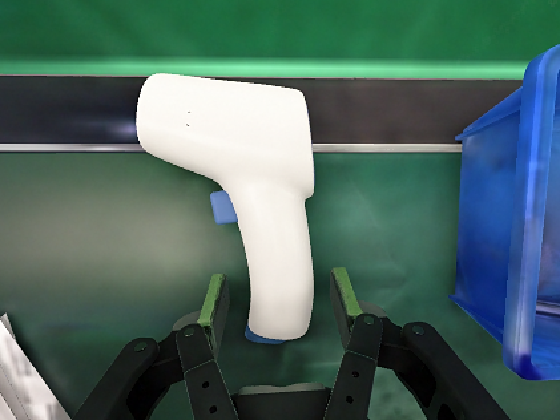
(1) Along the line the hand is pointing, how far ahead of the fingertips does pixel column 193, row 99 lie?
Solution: 1 centimeter
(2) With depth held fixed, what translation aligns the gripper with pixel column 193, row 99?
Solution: Left: 4 centimeters and up: 10 centimeters
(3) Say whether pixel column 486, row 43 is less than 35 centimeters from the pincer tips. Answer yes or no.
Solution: Yes
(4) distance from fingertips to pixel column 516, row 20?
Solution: 24 centimeters
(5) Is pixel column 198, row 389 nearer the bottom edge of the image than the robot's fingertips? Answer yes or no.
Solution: Yes
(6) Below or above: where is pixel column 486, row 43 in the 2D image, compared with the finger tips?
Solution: Above
